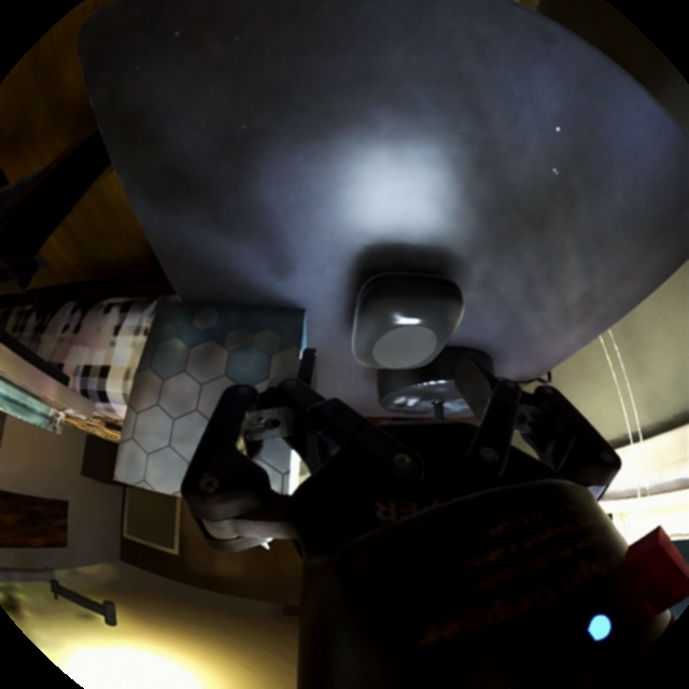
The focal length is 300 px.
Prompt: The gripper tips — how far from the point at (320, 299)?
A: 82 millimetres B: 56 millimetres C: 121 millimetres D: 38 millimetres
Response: B

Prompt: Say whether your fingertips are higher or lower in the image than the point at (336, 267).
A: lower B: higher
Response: A

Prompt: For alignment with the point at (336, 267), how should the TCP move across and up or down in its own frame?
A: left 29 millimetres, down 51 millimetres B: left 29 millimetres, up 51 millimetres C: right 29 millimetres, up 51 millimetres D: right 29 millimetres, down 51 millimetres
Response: B

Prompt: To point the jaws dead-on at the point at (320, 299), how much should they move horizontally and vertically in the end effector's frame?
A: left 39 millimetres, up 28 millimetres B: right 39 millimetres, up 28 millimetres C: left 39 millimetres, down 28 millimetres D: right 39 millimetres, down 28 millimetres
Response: A

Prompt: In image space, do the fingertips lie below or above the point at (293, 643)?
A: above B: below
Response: A

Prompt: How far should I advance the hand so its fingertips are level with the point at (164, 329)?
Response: 12 millimetres

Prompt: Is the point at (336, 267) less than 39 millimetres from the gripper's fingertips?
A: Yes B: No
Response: B

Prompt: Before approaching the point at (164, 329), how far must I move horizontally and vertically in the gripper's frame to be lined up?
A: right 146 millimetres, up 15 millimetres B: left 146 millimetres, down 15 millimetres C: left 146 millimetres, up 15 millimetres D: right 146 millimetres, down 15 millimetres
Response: C

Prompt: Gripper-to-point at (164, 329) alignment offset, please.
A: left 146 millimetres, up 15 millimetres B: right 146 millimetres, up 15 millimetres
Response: A

